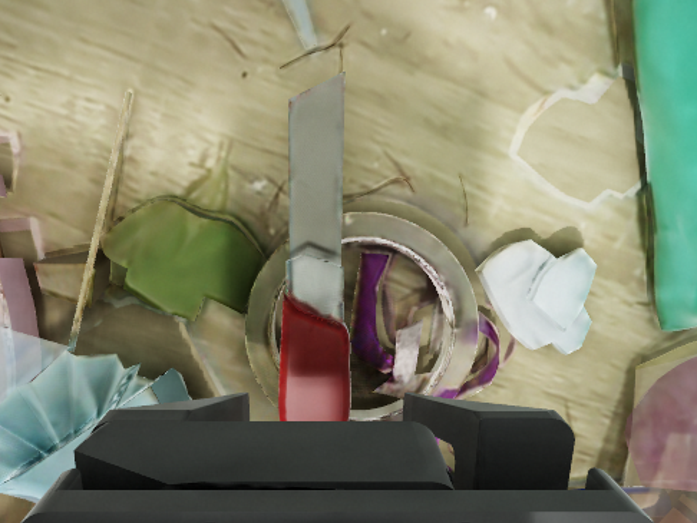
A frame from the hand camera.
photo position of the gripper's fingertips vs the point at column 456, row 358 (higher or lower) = lower
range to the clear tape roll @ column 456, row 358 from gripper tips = 7 cm
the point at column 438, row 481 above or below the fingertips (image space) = below
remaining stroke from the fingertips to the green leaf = 5 cm
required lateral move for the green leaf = left
